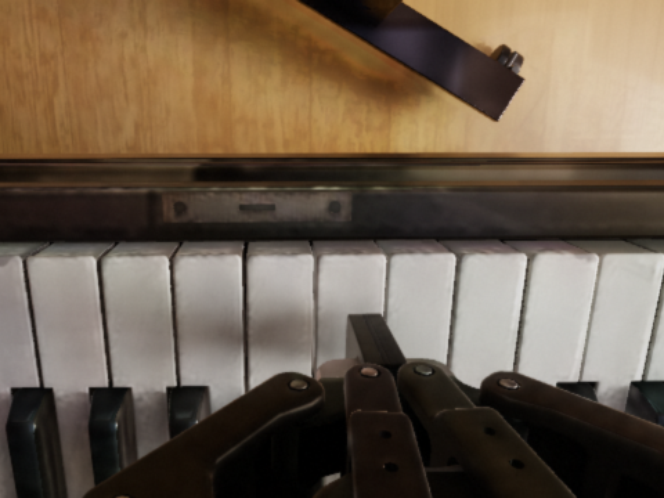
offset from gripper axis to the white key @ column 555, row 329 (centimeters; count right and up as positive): +6.8, +0.2
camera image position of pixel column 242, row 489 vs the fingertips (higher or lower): lower
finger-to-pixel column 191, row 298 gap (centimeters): 5.9
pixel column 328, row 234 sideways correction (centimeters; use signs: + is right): -0.9
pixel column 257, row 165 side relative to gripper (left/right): left
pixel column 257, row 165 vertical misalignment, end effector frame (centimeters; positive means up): +5.4
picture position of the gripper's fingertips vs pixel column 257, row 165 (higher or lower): lower
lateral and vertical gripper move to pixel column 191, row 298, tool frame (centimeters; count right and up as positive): -5.6, +1.4
